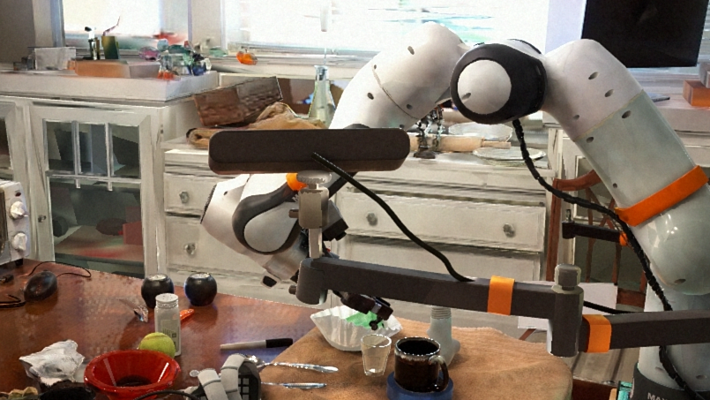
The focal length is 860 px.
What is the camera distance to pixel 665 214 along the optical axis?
41.17 inches

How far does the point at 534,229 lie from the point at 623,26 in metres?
0.668

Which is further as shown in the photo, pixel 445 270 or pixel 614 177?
pixel 445 270

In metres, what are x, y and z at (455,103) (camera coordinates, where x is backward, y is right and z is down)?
(-1.113, 0.129, -0.123)

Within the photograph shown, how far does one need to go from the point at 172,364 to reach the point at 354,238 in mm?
1552

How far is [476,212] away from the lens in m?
2.736

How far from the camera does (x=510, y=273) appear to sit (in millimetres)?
2806

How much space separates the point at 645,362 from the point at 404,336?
55.9 cm

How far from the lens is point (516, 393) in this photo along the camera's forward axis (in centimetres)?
141.7

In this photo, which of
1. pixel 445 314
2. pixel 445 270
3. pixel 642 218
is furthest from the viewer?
pixel 445 270

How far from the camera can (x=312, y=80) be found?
3.329 meters

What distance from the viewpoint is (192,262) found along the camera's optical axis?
3.117 m

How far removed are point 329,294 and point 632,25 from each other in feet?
4.350

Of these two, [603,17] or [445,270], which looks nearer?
[603,17]

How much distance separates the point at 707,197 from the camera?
105.2 cm

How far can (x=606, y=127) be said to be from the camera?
1.088 meters

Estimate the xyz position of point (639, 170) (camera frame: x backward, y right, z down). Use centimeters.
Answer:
(-107.9, 35.4, -3.6)

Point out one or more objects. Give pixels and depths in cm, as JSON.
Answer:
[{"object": "red bowl", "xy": [151, 366], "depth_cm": 144.2}, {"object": "blue tape roll", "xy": [409, 397], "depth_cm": 135.6}]
